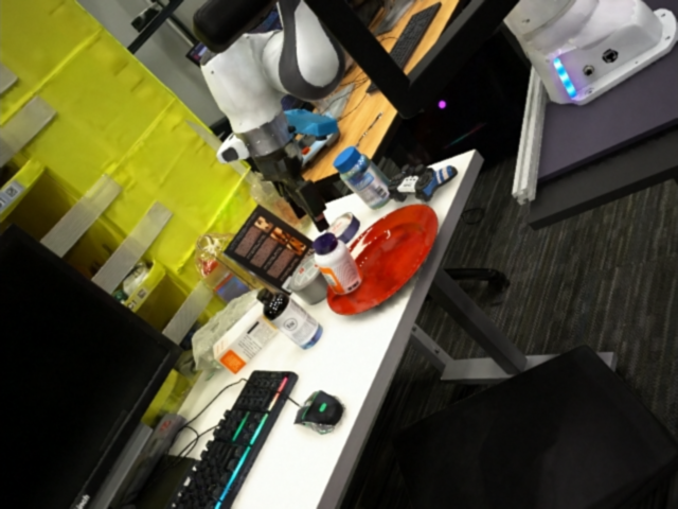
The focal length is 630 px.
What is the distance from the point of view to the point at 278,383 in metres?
1.091

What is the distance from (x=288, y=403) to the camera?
1.076 meters

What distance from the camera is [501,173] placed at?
257.5 centimetres

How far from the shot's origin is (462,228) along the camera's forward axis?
250.3cm

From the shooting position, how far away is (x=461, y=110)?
8.271ft

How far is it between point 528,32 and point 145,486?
106.9cm

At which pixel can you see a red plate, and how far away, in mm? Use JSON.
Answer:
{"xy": [407, 248], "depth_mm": 1138}

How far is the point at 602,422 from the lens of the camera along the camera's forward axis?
4.536ft

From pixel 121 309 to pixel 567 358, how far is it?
104.8 cm

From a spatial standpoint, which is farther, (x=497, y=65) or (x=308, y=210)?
(x=497, y=65)

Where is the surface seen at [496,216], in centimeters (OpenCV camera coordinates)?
(60.0, -14.3, 239.0)

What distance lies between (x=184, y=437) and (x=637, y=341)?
111.7 cm

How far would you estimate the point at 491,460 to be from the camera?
1.517 m

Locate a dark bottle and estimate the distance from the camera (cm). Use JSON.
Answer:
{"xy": [295, 331], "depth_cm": 112.5}

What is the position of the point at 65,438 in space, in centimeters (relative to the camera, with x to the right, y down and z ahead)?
(-46.3, 31.1, 106.0)

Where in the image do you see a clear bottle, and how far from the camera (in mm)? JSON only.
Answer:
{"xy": [357, 178], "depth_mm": 1291}

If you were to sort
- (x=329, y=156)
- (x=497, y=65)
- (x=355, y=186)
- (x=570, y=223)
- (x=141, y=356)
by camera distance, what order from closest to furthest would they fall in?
(x=141, y=356), (x=355, y=186), (x=329, y=156), (x=570, y=223), (x=497, y=65)

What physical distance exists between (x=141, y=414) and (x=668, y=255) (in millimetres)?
1395

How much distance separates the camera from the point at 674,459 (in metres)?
1.249

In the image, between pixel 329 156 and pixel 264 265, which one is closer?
pixel 264 265

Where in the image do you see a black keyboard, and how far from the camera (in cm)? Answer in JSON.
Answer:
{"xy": [211, 488], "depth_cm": 100.9}
